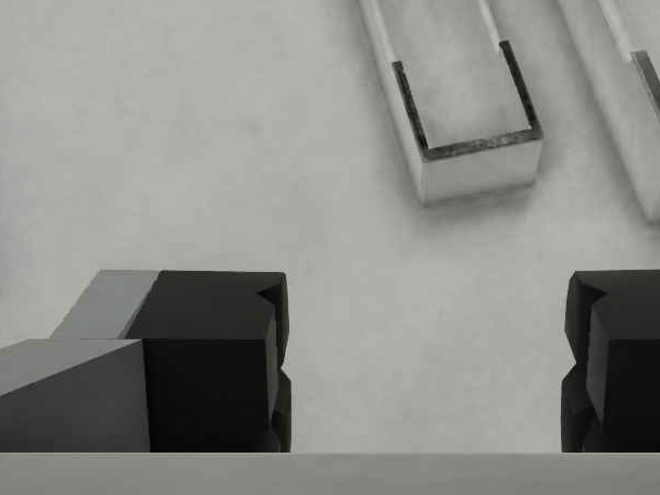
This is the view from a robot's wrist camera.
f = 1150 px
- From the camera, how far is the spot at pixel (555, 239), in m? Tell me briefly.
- The spot at pixel (555, 239) appears at a camera distance of 0.169 metres.
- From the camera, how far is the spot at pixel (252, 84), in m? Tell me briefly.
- The spot at pixel (252, 84) appears at a camera distance of 0.186 metres.
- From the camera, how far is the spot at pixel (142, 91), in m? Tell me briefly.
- The spot at pixel (142, 91) appears at a camera distance of 0.186 metres.
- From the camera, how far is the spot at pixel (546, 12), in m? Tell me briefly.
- The spot at pixel (546, 12) appears at a camera distance of 0.191 metres.
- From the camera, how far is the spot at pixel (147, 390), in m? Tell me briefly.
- The spot at pixel (147, 390) appears at a camera distance of 0.078 metres.
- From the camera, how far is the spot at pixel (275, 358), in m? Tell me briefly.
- The spot at pixel (275, 358) appears at a camera distance of 0.083 metres.
